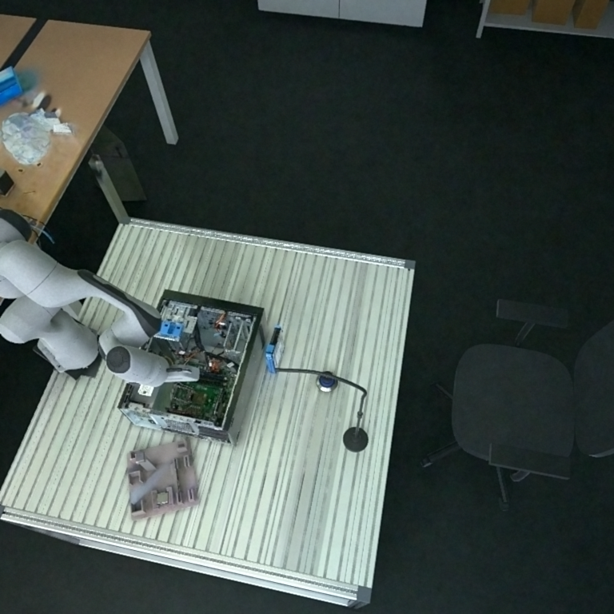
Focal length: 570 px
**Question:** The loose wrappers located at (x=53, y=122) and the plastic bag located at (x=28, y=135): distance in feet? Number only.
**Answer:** 0.5

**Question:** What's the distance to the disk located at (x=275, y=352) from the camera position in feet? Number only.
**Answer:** 6.2

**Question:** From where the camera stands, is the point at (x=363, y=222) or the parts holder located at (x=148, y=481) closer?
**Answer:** parts holder located at (x=148, y=481)

